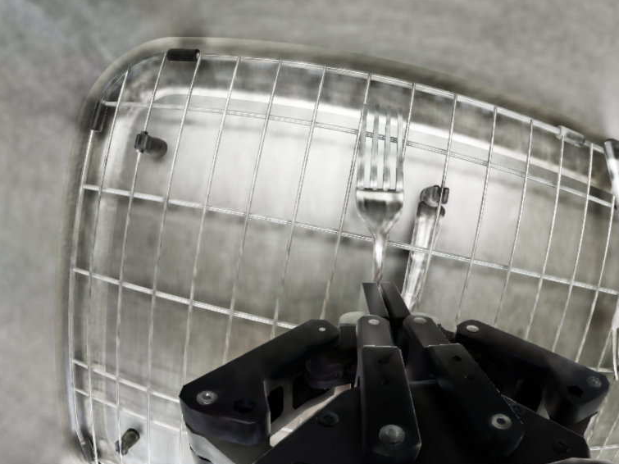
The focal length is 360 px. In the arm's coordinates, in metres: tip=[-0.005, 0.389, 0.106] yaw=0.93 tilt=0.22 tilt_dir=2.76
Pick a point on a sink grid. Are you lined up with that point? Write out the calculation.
Sink grid: pixel (132, 437)
Spot straight below the gripper: (364, 279)
Offset right in the image ≈ -0.176 m
Offset up in the image ≈ -0.145 m
Image right, in the arm's axes = (cos(yaw), sin(yaw)) = (cos(0.93), sin(0.93)) = (0.598, 0.802)
Image up, in the arm's axes = (-sin(yaw), cos(yaw)) = (-0.802, 0.598)
Move = offset right · image right + offset up · image up = -0.176 · (0.598, 0.802) + (-0.145) · (-0.802, 0.598) = (0.011, -0.228) m
New position = tip + move = (-0.005, 0.389) + (0.011, -0.228) = (0.006, 0.161) m
Distance to move = √(0.011² + (-0.228)²) = 0.228 m
Lined up (within 0.02 m)? 0.228 ≥ 0.02, so no
